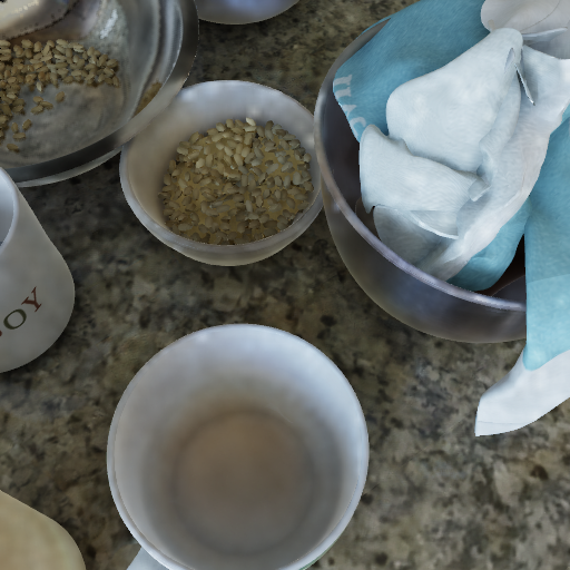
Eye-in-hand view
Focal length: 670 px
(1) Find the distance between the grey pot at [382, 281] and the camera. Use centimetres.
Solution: ~34.1 centimetres
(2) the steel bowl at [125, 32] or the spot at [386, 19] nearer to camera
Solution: the spot at [386, 19]
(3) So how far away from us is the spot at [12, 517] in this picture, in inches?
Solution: ~10.3 inches
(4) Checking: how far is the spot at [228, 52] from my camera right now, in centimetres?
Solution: ~54.0 centimetres
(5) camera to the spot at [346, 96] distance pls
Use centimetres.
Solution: ~34.6 centimetres
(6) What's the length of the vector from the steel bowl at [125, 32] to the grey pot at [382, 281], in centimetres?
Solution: ~31.5 centimetres
